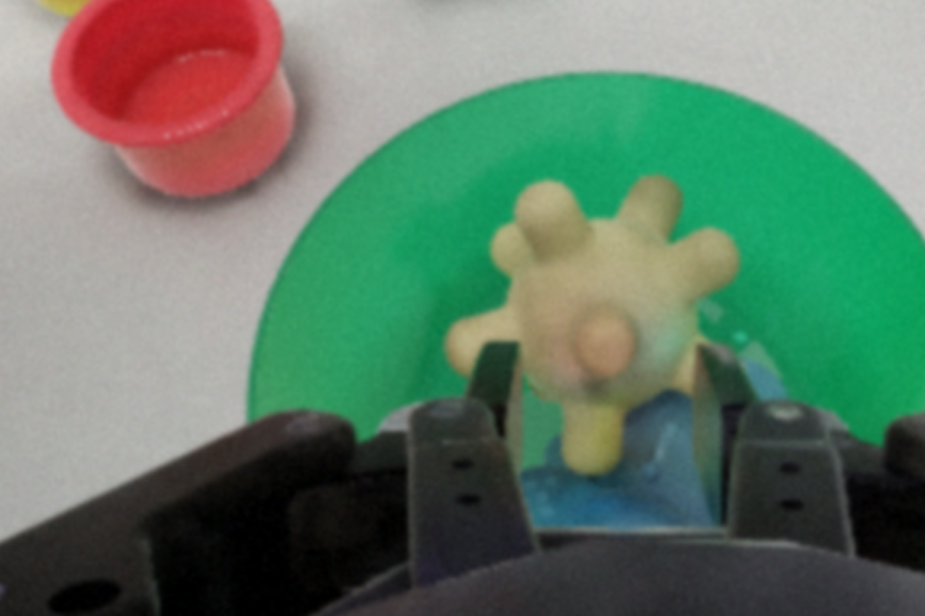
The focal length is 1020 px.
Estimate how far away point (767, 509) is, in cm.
10.0
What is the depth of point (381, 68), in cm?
35.5
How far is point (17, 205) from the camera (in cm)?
32.9
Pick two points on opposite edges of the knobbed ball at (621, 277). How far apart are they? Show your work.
True size ≈ 6.0 cm
Opposite edges: (530, 385), (682, 207)
Size in the image = sqrt((682 - 530)^2 + (385 - 207)^2) = 234 px
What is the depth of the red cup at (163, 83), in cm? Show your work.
True size ≈ 6.4 cm
Opposite edges: (57, 99), (280, 67)
Size in the image = sqrt((280 - 57)^2 + (99 - 67)^2) = 225 px
Distance from the camera = focal length * true size / size in the image = 1020 * 6.4 / 225 = 29.0 cm
